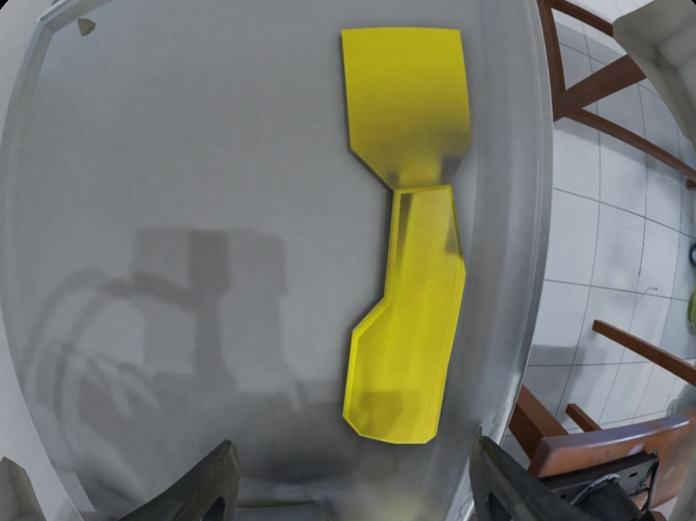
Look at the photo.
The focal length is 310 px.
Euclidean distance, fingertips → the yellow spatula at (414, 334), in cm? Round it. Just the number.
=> 6
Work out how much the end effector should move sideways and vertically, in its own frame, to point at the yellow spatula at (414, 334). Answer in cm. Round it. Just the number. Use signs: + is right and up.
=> [2, 2]
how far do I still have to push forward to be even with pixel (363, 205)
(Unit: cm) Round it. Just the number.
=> 7
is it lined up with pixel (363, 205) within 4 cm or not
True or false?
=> false
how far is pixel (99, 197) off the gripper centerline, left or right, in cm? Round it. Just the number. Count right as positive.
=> -15
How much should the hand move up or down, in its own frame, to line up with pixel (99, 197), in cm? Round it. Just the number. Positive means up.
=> 8
